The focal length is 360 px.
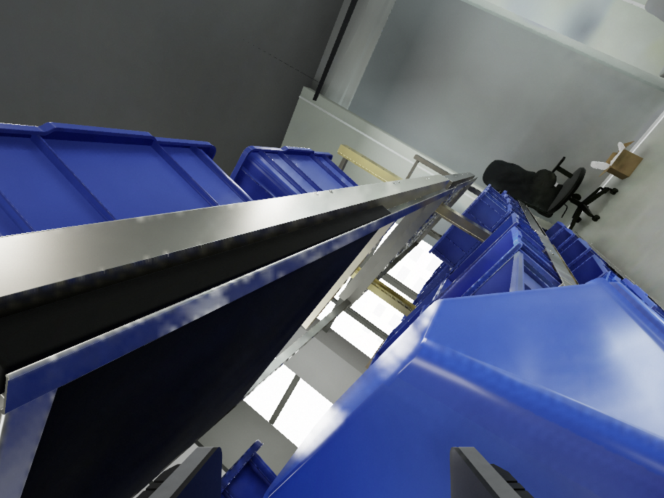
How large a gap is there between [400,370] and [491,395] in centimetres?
6.0

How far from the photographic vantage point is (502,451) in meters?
0.166

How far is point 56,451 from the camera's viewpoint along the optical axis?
1.145ft

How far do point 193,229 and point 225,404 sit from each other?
0.845 meters

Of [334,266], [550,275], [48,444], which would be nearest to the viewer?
[48,444]

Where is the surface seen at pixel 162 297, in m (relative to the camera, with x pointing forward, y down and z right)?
(0.310, 0.042, -0.145)

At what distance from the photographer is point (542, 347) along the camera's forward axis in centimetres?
22.4

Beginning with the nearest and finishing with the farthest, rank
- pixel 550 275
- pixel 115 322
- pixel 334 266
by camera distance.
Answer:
pixel 115 322 < pixel 334 266 < pixel 550 275

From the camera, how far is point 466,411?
0.614 ft

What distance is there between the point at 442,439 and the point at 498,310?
13.9cm

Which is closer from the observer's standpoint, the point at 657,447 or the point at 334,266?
the point at 657,447

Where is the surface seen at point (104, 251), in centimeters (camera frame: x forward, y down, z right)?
(29.5, 0.2, -18.4)

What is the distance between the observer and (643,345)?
0.718ft

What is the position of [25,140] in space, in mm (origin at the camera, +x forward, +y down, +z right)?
(370, -108, -307)

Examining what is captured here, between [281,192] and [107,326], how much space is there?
1.475 feet

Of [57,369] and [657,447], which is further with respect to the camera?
[57,369]

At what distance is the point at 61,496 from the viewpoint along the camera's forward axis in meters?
0.460

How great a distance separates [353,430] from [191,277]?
206 millimetres

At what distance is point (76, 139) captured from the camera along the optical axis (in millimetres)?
415

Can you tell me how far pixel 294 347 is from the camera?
1662 mm

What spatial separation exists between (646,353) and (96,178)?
0.493m

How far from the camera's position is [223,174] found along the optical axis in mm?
544

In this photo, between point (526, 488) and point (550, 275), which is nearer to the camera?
point (526, 488)
